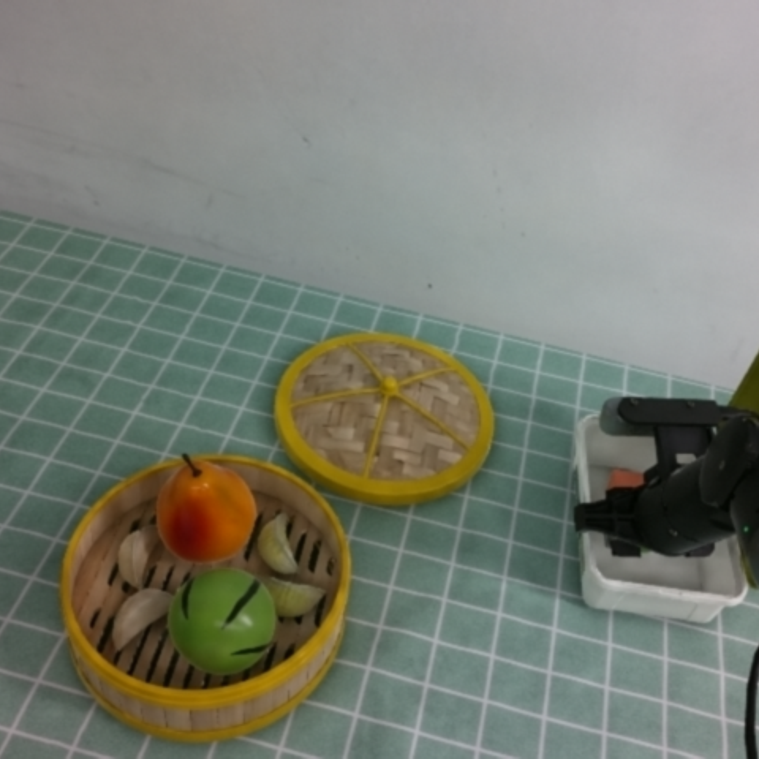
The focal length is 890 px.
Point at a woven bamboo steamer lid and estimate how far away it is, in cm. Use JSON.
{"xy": [386, 448], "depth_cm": 83.5}
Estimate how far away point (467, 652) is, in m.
0.72
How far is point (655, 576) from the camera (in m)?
0.79
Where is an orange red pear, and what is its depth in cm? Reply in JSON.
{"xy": [212, 528], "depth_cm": 68.4}
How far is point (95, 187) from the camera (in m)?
1.02
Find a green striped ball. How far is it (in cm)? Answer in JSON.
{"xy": [211, 623], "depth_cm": 61.4}
